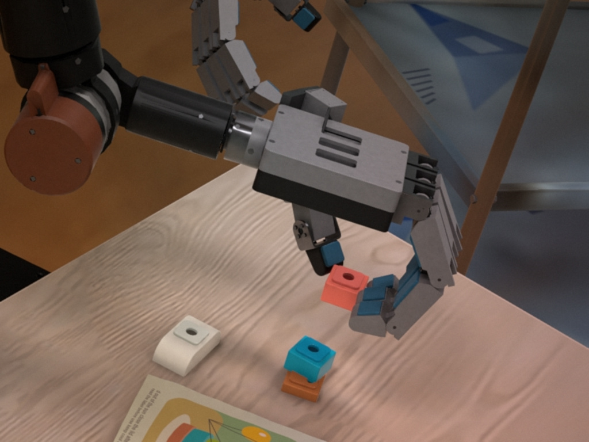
How far away from the viewer does the blue brick located at (302, 358) sit? Reply in plain English.
1.7 metres from the camera.
Is the white curved brick located at (196, 346) small enough across to fit a 0.08 metres opening? Reply YES or NO.
YES
